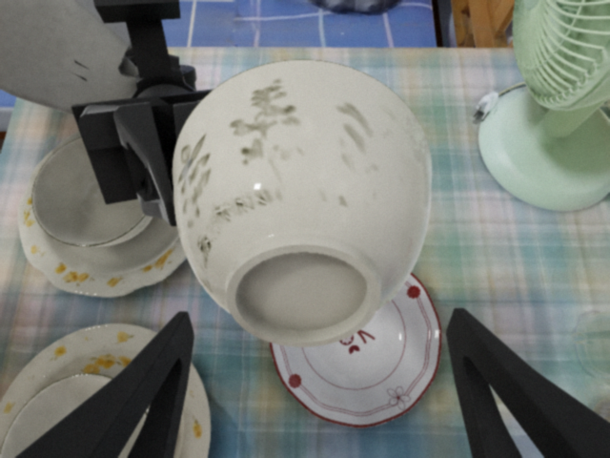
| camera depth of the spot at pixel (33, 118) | 52.6 centimetres |
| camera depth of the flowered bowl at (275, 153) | 13.2 centimetres |
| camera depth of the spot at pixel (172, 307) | 44.9 centimetres |
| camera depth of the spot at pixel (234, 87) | 15.7 centimetres |
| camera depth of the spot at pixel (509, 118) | 50.4 centimetres |
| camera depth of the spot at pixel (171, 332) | 11.8 centimetres |
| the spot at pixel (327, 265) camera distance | 13.8 centimetres |
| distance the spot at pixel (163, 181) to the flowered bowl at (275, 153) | 7.4 centimetres |
